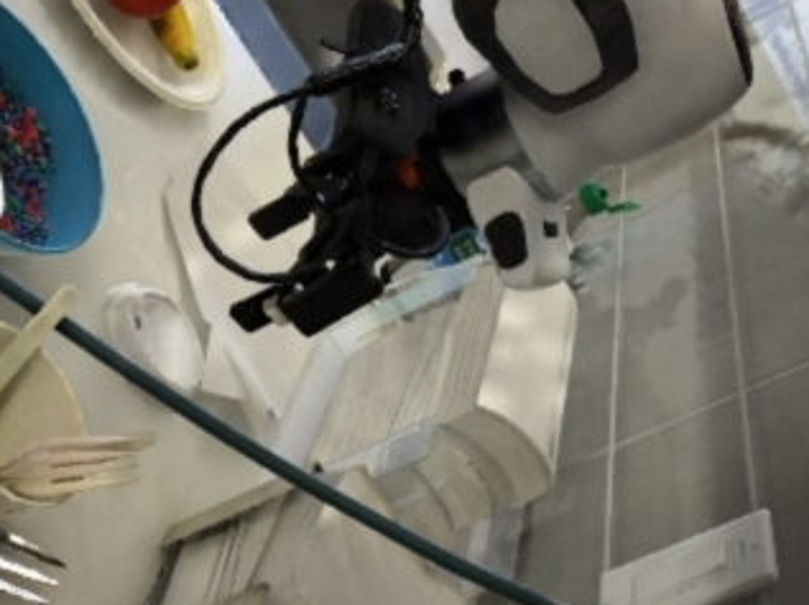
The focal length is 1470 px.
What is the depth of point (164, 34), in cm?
116.7
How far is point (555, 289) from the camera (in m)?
1.124
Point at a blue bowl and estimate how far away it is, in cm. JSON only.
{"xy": [67, 220], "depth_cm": 86.1}
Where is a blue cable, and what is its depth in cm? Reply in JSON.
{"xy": [253, 448], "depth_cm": 68.8}
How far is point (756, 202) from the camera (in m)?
1.272
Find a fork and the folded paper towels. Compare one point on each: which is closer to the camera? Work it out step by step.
Fork: pixel (42, 473), depth ≈ 63.7 cm
Folded paper towels: pixel (539, 361), depth ≈ 102.7 cm
Depths: 63.7 < 102.7
Closer to the camera: fork
